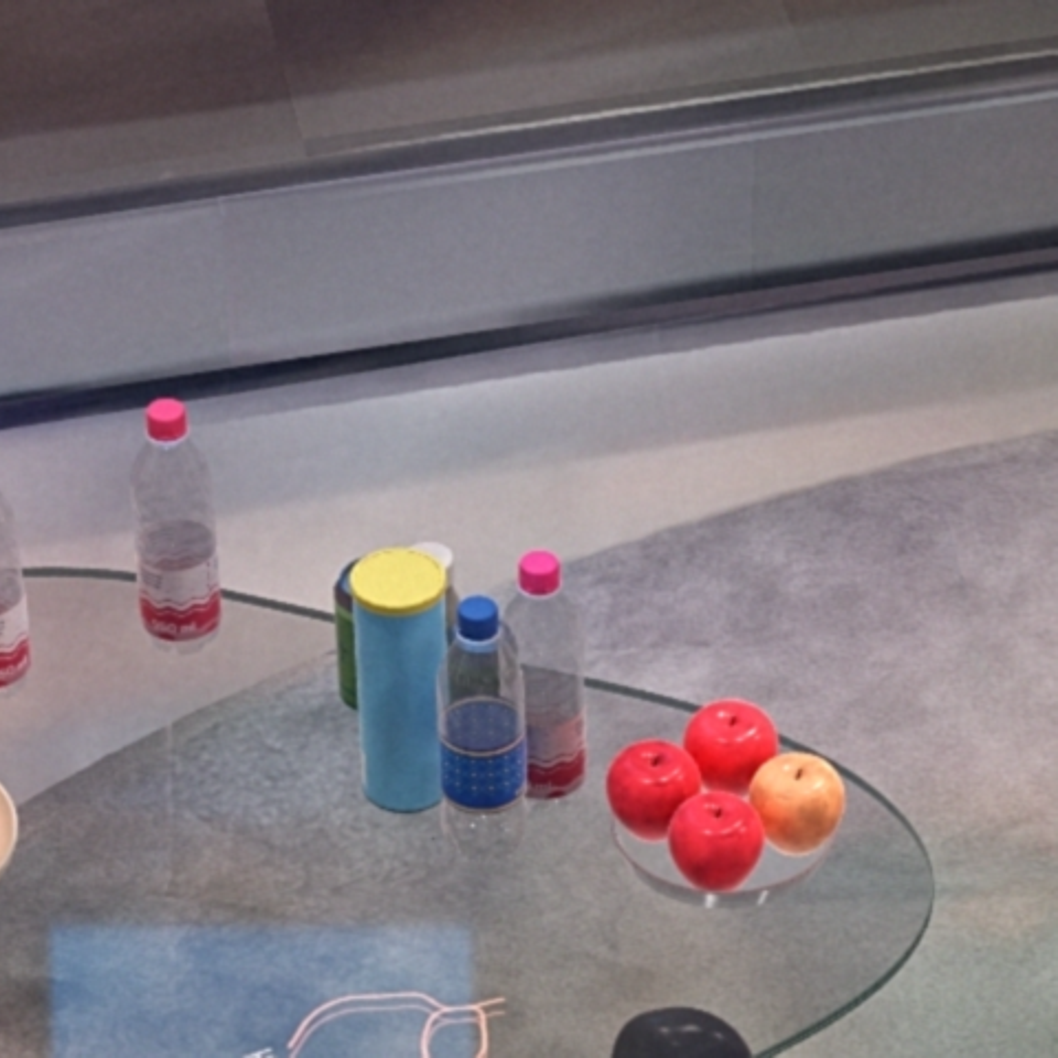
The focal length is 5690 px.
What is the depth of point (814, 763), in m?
4.189
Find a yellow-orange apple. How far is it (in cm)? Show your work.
Location: (807, 807)
Edges: (779, 756), (819, 847)
Size in the image = sqrt((819 - 779)^2 + (847 - 756)^2) = 99 px
True size ≈ 7.3 cm
Depth = focal length * true size / size in the image = 5690 * 7.3 / 99 = 419.6 cm
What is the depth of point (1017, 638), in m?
5.038
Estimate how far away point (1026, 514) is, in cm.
518.3
